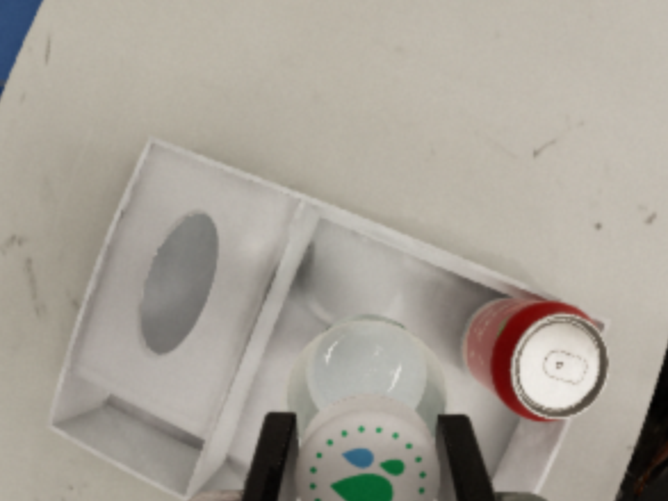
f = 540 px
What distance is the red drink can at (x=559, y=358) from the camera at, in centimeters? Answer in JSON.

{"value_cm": 24.8}

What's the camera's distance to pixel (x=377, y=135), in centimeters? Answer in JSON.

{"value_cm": 37.9}

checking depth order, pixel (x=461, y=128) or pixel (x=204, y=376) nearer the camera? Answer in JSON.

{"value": "pixel (x=204, y=376)"}

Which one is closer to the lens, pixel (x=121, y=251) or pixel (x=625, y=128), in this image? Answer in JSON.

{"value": "pixel (x=121, y=251)"}

